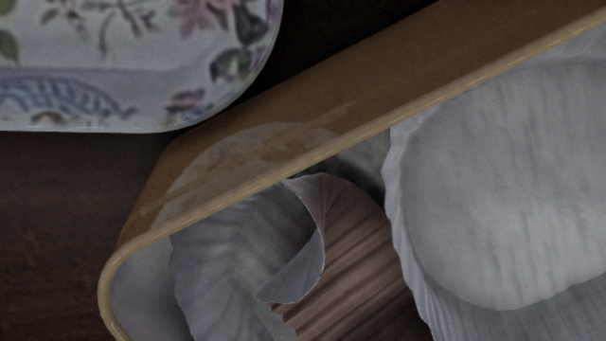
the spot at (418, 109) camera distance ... 0.09 meters
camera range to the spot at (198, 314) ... 0.13 meters
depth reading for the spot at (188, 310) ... 0.12 meters
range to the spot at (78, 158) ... 0.15 meters
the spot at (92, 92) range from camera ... 0.13 meters
